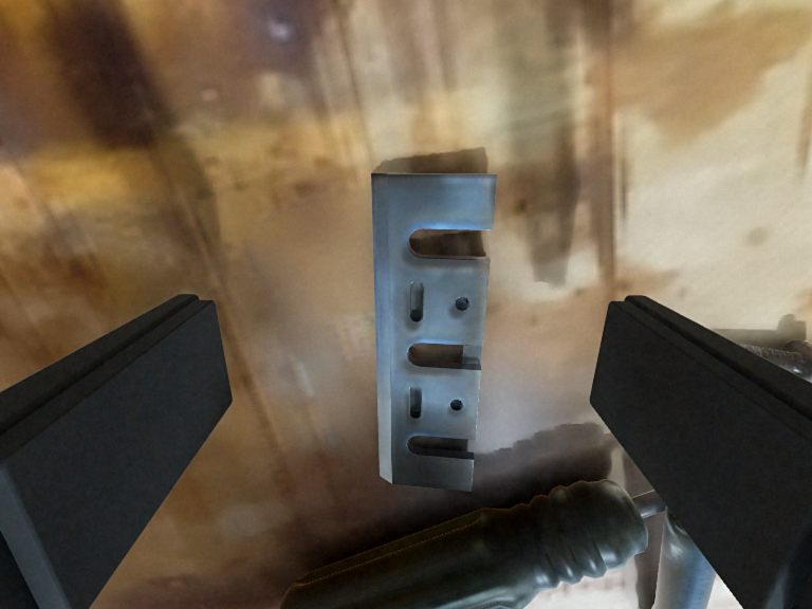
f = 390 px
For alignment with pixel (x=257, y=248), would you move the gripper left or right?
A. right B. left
B
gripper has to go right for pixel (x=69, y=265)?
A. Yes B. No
B
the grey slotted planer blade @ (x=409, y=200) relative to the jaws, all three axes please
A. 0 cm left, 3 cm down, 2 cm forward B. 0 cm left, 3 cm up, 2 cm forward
B
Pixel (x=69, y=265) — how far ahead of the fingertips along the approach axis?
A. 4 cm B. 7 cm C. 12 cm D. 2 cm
D
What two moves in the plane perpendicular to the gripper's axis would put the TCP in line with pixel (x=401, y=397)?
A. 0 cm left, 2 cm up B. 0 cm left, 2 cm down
B
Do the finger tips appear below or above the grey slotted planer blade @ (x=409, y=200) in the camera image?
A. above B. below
B
